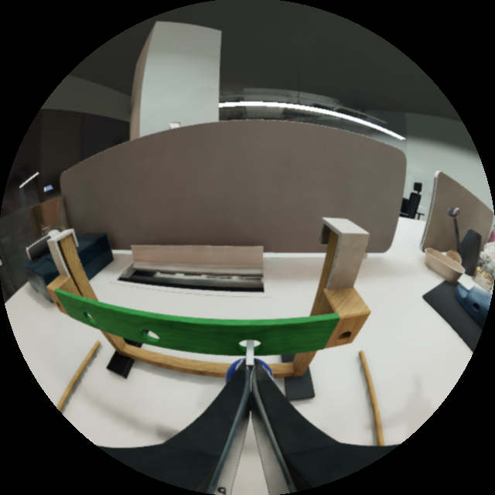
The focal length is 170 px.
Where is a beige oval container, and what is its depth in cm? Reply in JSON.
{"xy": [436, 266], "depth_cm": 31.3}
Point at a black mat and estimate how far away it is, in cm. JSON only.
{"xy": [434, 295], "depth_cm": 23.8}
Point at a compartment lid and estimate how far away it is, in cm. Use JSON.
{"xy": [233, 260], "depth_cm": 40.9}
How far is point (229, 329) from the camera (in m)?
0.077
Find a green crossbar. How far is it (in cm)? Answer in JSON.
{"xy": [277, 335], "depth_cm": 8.0}
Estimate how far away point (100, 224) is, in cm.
42.2
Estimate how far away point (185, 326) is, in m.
0.078
